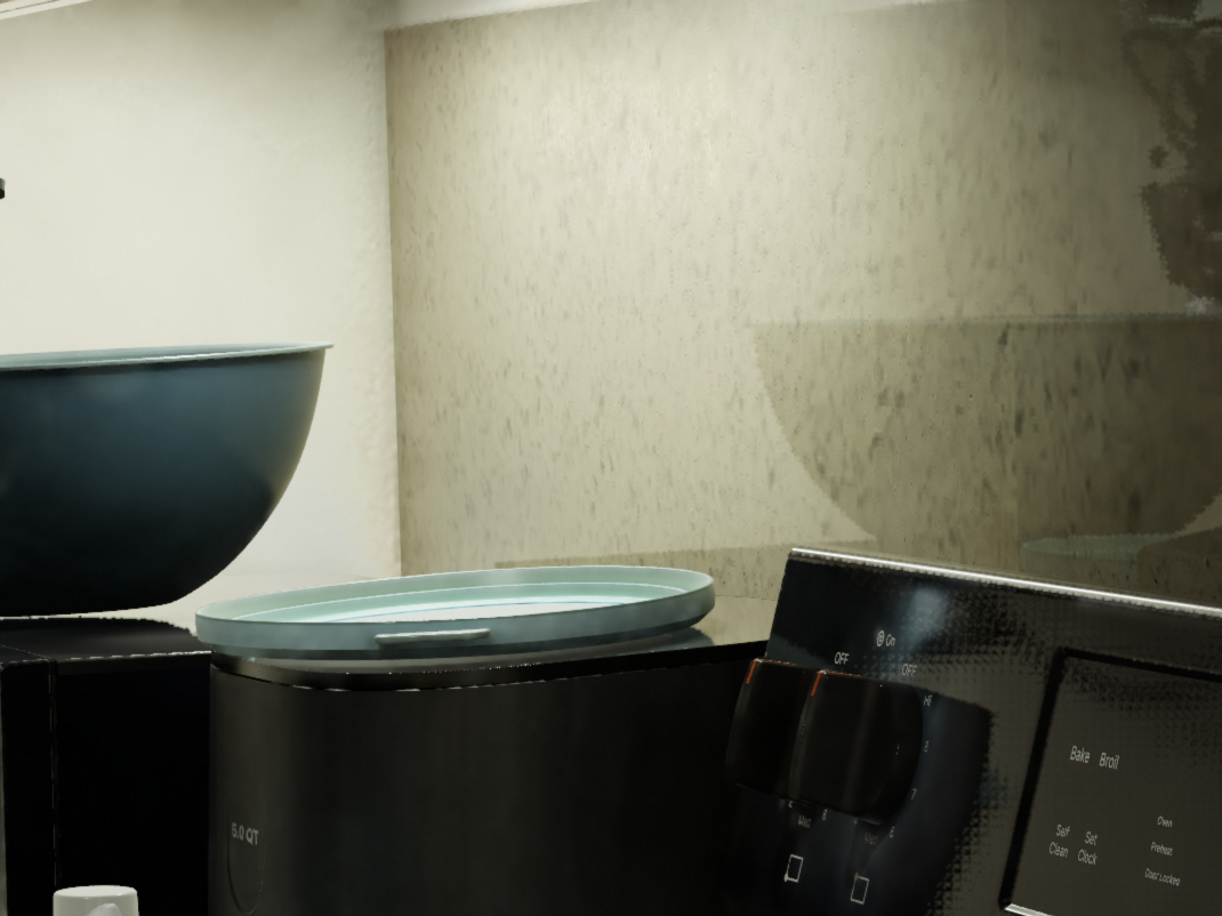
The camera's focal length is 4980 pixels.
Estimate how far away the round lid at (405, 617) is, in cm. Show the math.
Real size: about 21.7 cm
Edges: (196, 630), (714, 598)
Size in pixels = sqrt((714 - 196)^2 + (630 - 598)^2) = 519 px
Depth = focal length * real size / size in pixels = 4980 * 21.7 / 519 = 208.2 cm
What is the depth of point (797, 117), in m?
2.242
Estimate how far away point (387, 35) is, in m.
2.823
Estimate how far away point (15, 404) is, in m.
2.365
